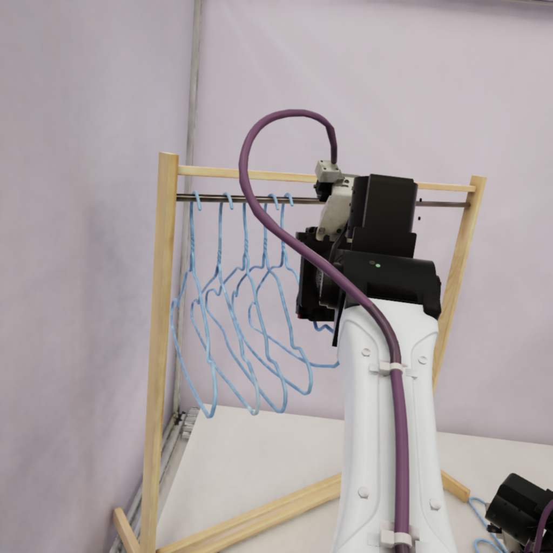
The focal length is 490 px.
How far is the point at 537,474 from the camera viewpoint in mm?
1061

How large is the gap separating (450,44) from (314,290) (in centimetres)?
70.5

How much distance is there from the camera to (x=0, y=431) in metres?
0.453

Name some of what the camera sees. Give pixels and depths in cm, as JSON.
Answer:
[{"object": "wooden clothes rack", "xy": [159, 365], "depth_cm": 60.3}, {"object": "blue hanger", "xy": [217, 268], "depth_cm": 64.1}]

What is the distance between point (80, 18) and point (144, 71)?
0.205m

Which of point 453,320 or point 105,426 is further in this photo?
point 453,320

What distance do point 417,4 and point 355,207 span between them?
71.3 cm

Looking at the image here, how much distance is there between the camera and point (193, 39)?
3.084 ft

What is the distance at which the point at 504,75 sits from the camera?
3.164 ft

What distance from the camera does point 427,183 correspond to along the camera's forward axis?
805 mm

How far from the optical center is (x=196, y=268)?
1106 mm

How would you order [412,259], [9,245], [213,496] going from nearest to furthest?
[412,259]
[9,245]
[213,496]

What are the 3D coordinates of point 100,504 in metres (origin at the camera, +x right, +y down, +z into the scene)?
(-0.269, 0.348, 0.750)

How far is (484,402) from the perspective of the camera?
116.3cm

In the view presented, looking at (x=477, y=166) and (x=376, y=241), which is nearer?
(x=376, y=241)

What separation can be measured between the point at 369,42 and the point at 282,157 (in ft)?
0.910

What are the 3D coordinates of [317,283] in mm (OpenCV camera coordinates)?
(42, 7, 496)

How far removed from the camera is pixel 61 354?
55.6cm
